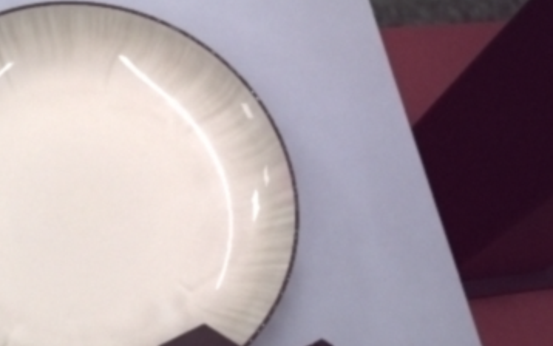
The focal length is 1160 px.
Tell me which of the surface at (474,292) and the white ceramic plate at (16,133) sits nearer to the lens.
the white ceramic plate at (16,133)

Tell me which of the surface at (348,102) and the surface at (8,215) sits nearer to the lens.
the surface at (8,215)

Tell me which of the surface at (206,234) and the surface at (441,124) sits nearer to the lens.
the surface at (206,234)

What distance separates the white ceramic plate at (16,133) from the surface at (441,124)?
~702 millimeters

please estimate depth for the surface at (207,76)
~534 millimeters

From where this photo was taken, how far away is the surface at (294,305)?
~525 millimeters

